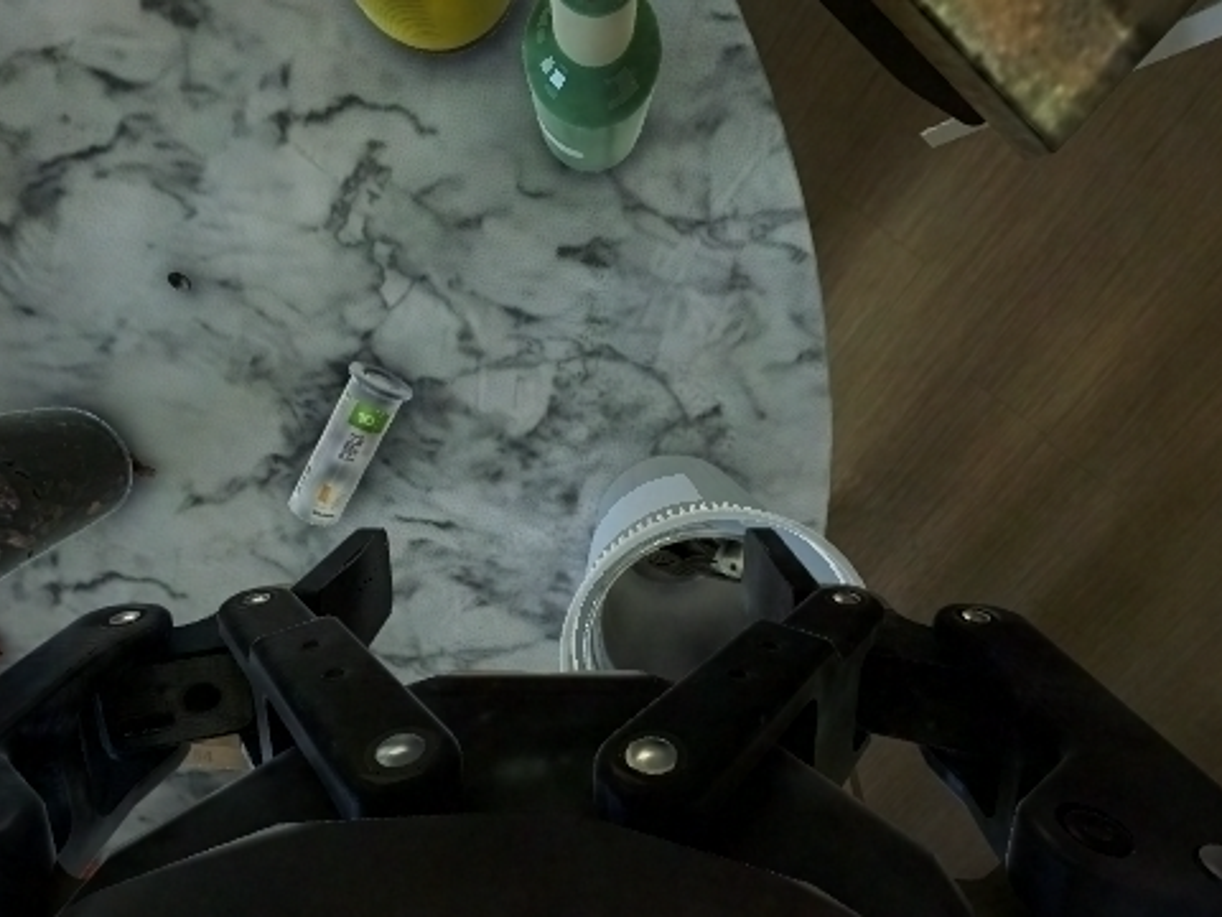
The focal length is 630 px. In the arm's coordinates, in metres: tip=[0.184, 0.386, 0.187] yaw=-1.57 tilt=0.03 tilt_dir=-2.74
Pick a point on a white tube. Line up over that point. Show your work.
White tube: pixel (311, 495)
Spot straight below the gripper: (577, 412)
Error right in the image ≈ -0.138 m
Error up in the image ≈ -0.038 m
Image right, in the arm's axes = (cos(yaw), sin(yaw)) = (cos(-1.57), sin(-1.57)) = (0.001, -1.000)
Image up, in the arm's axes = (-sin(yaw), cos(yaw)) = (1.000, 0.001)
Move = error right * image right + error up * image up = -0.138 * (0.001, -1.000) + (-0.038) * (1.000, 0.001) = (-0.038, 0.138) m
Target = tip + move = (0.184, 0.386) + (-0.038, 0.138) = (0.146, 0.524) m
Length of the move = sqrt((-0.038)^2 + 0.138^2) = 0.143 m
Already lined up (within 0.02 m)? 0.143 >= 0.02, so no
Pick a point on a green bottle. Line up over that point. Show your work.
Green bottle: pixel (584, 52)
Spot straight below the gripper: (577, 412)
Error right in the image ≈ 0.005 m
Error up in the image ≈ 0.133 m
Image right, in the arm's axes = (cos(yaw), sin(yaw)) = (cos(-1.57), sin(-1.57)) = (0.001, -1.000)
Image up, in the arm's axes = (-sin(yaw), cos(yaw)) = (1.000, 0.001)
Move = error right * image right + error up * image up = 0.005 * (0.001, -1.000) + 0.133 * (1.000, 0.001) = (0.133, -0.005) m
Target = tip + move = (0.184, 0.386) + (0.133, -0.005) = (0.317, 0.381) m
Length of the move = sqrt(0.133^2 + (-0.005)^2) = 0.133 m
Already lined up (within 0.02 m)? 0.133 >= 0.02, so no
